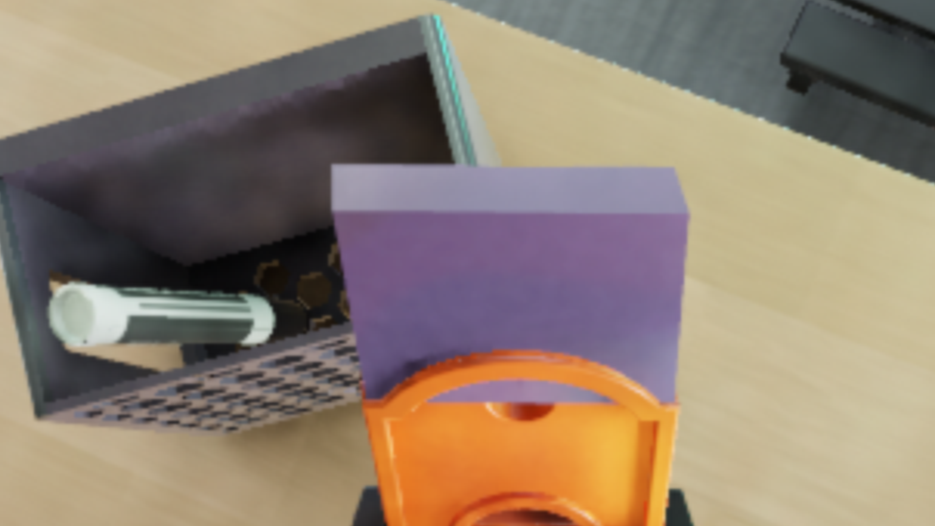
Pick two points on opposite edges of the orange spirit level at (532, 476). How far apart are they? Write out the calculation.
True span ≈ 4.2 cm
Edge pixels: (378, 476), (671, 476)
Span in pixels = 671 − 378 = 293 px
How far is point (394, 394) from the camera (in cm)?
14.2
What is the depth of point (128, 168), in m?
0.315
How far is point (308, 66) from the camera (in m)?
0.291
